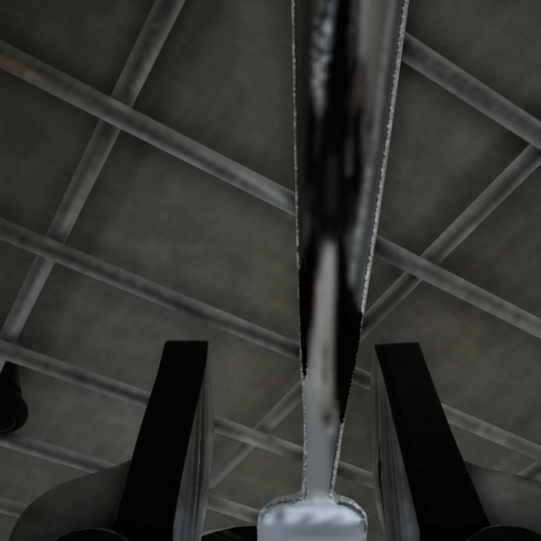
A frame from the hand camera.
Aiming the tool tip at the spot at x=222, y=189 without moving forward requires 0.5 in left and 0.9 in up.
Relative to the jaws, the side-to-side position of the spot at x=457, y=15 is 1.0 in right.
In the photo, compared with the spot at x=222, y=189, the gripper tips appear lower.
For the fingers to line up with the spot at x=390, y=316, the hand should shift 0.9 in right.
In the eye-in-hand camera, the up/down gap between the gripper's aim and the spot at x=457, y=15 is 2.2 in up.
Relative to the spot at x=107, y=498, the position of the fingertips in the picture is higher.
